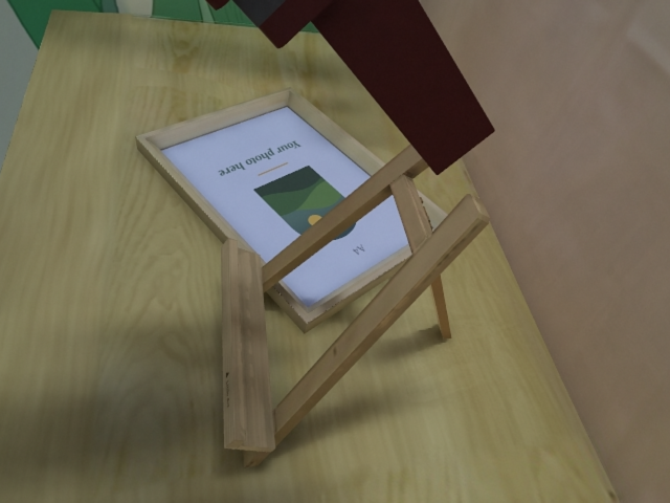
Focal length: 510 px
Check whether the surface at (408, 116) lies at a greater depth than the light wooden easel stand at pixel (241, 268). (Y/N)
=> N
Quick one: depth of the surface at (276, 27)?
=> about 9.6 centimeters
depth of the surface at (386, 275) relative to the surface at (242, 413), how much more
=> about 17.3 centimeters
Is the surface at (441, 254) in excess of 70 centimeters from the lens? (Y/N)
=> N
Pick the farther one: the surface at (380, 319) or the surface at (305, 325).
=> the surface at (305, 325)
how far apart the surface at (242, 413) and the light wooden easel stand at pixel (241, 268)
=> about 13.8 centimeters
Estimate the true distance between the surface at (408, 116) and the surface at (380, 319).
=> about 18.8 centimeters
